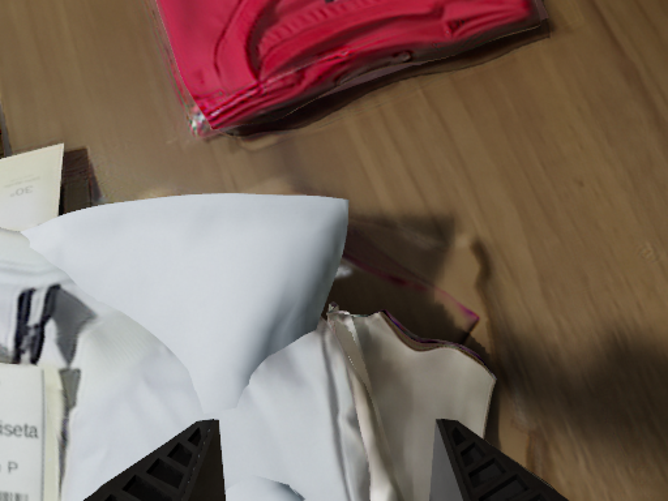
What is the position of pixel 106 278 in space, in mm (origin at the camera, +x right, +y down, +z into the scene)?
(-89, 11, 180)

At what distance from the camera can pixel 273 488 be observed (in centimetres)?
16.6

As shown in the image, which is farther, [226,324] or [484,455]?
[226,324]

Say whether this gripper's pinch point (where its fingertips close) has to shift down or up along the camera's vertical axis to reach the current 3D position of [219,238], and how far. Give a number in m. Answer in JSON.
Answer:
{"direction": "up", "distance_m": 0.051}

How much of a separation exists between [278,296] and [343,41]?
6.00 inches

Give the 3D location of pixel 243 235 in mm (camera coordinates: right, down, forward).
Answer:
(-32, -5, 162)

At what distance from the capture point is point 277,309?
0.169 meters

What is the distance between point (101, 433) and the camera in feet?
0.567

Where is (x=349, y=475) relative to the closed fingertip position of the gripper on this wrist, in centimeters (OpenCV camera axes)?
(0.7, 3.3, 6.5)

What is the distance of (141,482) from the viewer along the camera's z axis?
3.15 inches

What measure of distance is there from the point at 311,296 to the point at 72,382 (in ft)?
0.317

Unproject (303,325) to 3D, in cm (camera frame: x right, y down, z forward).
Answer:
(-1.1, 2.8, 17.3)

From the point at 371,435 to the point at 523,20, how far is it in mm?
216

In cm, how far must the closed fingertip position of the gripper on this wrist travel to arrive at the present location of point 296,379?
7.1

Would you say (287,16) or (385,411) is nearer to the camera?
(385,411)

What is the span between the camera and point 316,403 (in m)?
0.167

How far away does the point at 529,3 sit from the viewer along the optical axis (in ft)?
0.785

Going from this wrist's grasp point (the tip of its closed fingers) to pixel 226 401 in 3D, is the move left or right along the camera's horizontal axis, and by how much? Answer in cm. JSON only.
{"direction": "left", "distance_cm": 3.8}

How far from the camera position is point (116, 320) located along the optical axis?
179 millimetres

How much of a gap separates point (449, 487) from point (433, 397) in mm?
123

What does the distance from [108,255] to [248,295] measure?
0.198ft

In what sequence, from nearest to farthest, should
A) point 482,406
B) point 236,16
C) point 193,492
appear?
point 193,492
point 482,406
point 236,16

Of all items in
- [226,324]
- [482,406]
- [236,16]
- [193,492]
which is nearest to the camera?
[193,492]

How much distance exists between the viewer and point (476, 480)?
8.1cm

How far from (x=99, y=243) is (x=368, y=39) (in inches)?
6.52

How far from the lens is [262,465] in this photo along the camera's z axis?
0.168 m
